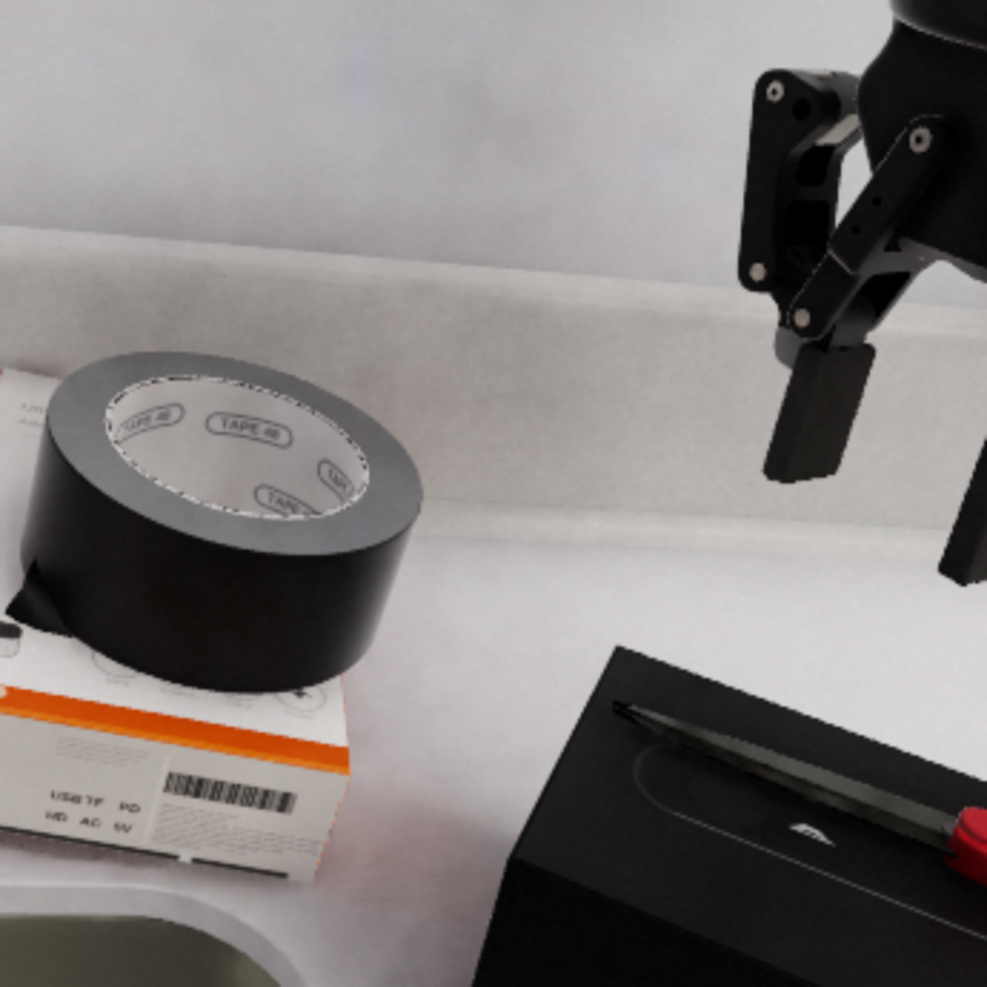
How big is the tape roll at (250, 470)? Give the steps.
Real size: about 11.0 cm
Opposite edges: (31, 478), (400, 570)
Size in pixels = sqrt((400 - 31)^2 + (570 - 478)^2) = 380 px
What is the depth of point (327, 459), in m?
0.488
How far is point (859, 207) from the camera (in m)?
0.382
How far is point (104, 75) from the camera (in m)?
0.541
